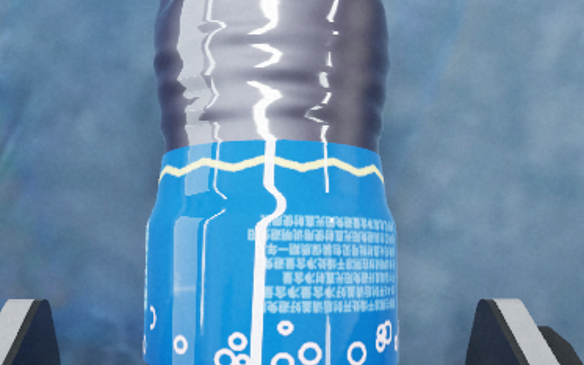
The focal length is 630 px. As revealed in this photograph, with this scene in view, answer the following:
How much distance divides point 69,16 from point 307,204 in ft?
0.328

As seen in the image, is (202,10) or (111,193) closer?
(202,10)

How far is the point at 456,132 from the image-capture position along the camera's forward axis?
17.7cm

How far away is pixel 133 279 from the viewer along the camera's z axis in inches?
6.57

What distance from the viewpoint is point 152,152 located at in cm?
17.2

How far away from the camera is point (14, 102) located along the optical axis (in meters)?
0.171

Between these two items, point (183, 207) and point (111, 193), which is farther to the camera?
point (111, 193)

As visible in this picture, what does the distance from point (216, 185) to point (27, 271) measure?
0.076m

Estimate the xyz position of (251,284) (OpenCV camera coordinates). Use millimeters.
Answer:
(-7, 18, 114)

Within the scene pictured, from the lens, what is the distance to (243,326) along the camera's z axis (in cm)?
11.4

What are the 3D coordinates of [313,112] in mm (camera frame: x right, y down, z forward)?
(4, -14, 123)

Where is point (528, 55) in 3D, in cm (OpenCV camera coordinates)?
(6.5, -3.5, 18.1)

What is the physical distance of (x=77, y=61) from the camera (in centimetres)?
17.4

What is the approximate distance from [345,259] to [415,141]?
0.067 metres

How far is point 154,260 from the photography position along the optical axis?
0.127 m

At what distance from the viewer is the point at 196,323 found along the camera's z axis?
0.382 feet

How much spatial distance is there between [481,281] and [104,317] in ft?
0.332

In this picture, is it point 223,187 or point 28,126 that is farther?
point 28,126

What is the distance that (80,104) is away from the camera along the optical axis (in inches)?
6.78

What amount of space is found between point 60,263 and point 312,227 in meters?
0.083
